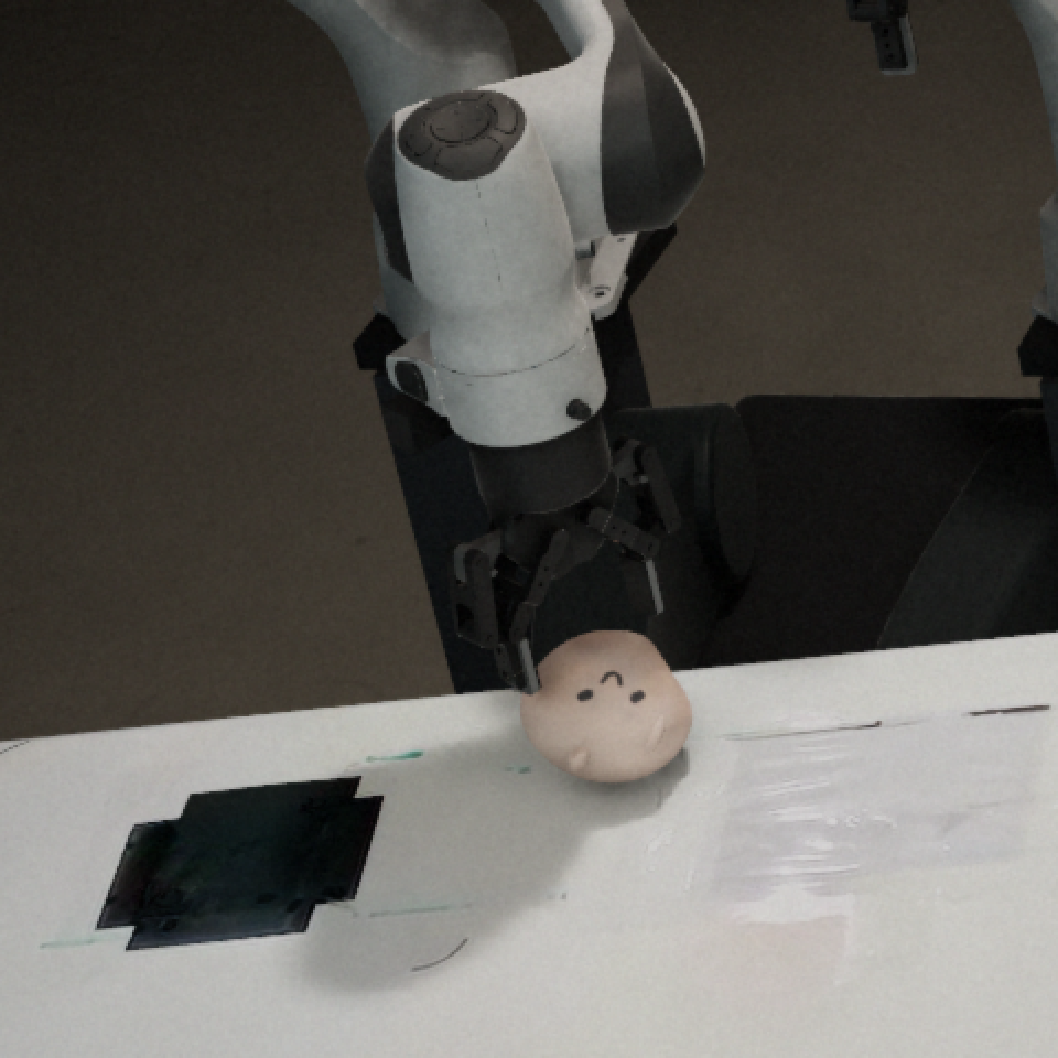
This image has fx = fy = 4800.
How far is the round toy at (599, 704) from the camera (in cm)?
273.8
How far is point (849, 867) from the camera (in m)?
2.618
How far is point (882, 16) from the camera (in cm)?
271.1
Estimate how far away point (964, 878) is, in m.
2.589
